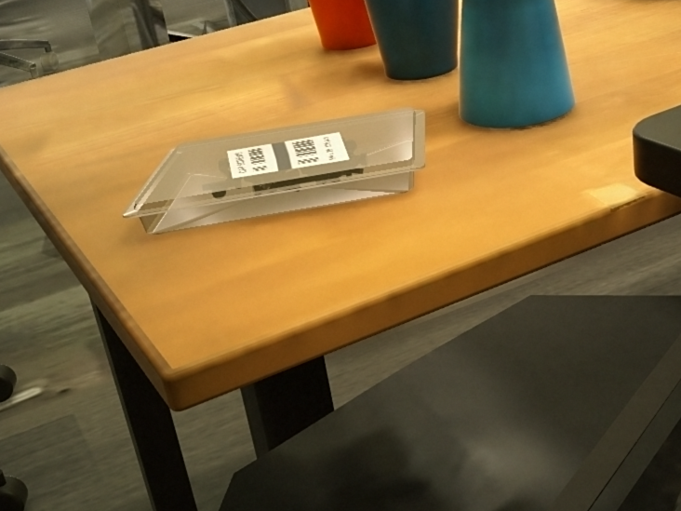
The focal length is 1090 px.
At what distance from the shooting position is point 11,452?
1.826m

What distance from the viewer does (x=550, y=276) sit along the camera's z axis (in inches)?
81.64

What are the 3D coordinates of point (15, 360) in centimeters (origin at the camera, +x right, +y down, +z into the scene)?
(-62.5, 20.3, 211.9)

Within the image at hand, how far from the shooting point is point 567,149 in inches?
25.38

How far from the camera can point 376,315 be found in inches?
20.31

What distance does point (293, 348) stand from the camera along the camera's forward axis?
501 mm

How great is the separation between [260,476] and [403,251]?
19.6cm

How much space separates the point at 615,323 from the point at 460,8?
61.0 centimetres

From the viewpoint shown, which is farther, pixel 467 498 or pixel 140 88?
pixel 140 88

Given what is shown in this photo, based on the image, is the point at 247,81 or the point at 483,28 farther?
the point at 247,81

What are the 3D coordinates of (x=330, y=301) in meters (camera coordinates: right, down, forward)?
(-0.005, 0.022, 0.518)

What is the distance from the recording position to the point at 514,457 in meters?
0.376

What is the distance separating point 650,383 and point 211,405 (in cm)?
150.5

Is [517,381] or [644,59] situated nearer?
[517,381]

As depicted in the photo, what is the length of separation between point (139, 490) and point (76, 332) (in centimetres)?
59.2

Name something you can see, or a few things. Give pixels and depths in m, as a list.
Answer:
- light blue cup (496, 66): 0.678 m
- dark blue cup (431, 29): 0.794 m

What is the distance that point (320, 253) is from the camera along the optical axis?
0.568 metres

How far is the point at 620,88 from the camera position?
0.728 meters
